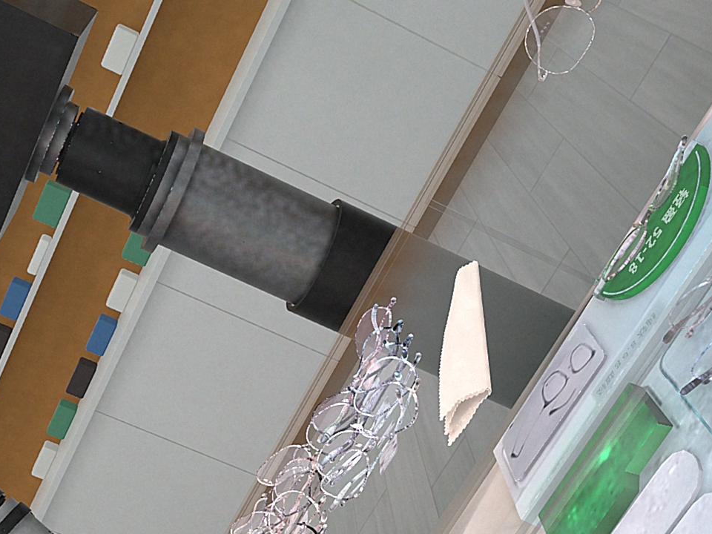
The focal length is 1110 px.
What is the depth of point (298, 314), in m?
1.409
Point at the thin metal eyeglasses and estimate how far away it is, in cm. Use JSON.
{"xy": [570, 40], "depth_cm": 81.7}
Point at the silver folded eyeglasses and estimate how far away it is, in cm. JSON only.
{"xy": [397, 402], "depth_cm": 83.8}
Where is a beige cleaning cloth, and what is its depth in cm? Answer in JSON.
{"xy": [466, 349], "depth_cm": 77.8}
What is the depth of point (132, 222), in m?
1.340
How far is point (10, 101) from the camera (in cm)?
123.9
